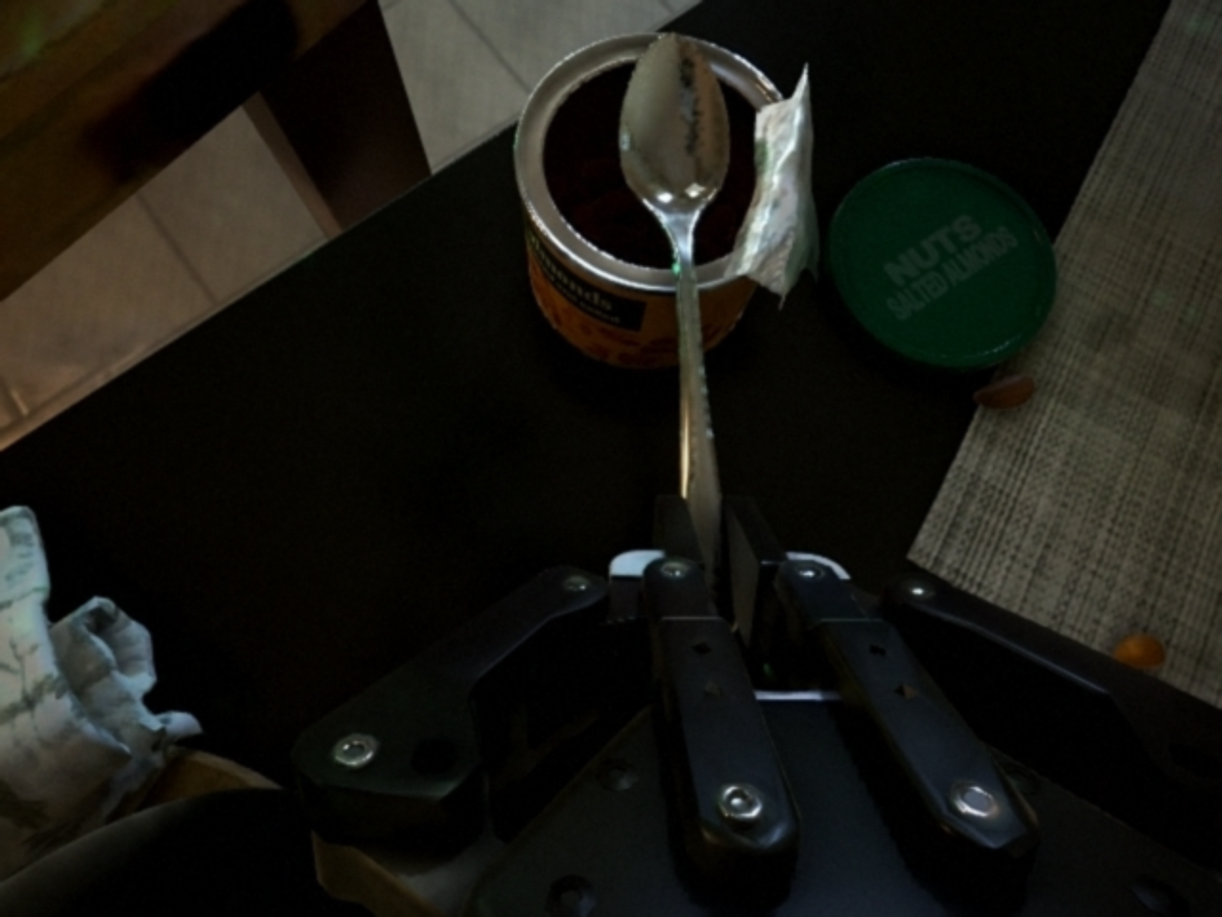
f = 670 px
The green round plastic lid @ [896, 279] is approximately 87mm in width.
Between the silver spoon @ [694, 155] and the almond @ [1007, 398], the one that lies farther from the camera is the almond.
